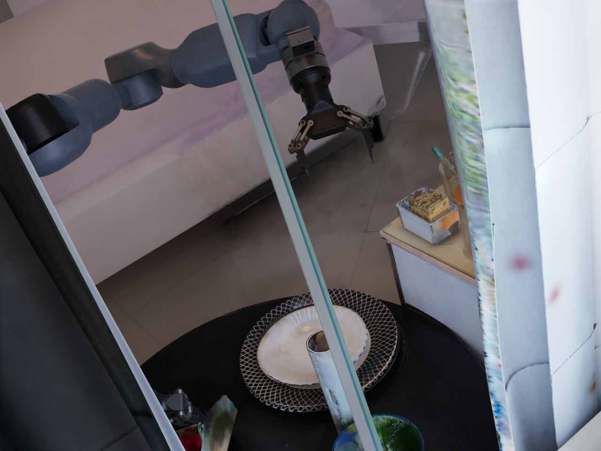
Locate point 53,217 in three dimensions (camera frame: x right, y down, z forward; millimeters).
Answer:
(-156, -5, 600)

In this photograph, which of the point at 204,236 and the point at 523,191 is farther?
the point at 204,236

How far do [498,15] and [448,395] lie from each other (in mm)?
727

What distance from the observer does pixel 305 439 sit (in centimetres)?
149.4

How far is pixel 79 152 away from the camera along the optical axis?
5.135 ft

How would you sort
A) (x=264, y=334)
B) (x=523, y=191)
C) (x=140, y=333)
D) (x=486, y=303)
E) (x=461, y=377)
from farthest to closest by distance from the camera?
(x=140, y=333)
(x=264, y=334)
(x=461, y=377)
(x=523, y=191)
(x=486, y=303)

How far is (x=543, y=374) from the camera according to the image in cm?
125.7

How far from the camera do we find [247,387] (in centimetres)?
158.8

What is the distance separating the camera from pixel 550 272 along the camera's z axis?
3.478ft

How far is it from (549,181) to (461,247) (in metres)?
0.526

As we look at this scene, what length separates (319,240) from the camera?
315.6cm

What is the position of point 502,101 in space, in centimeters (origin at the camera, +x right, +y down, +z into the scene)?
(21.3, -13.1, 100.3)

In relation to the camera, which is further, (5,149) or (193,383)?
(193,383)

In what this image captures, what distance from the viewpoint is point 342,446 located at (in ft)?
4.592

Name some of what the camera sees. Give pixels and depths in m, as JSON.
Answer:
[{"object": "white sachet holder", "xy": [413, 225], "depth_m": 1.543}, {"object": "pale curtain", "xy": [543, 60], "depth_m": 0.901}]

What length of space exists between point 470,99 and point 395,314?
0.897 m

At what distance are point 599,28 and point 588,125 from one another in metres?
0.107

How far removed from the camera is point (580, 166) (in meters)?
1.017
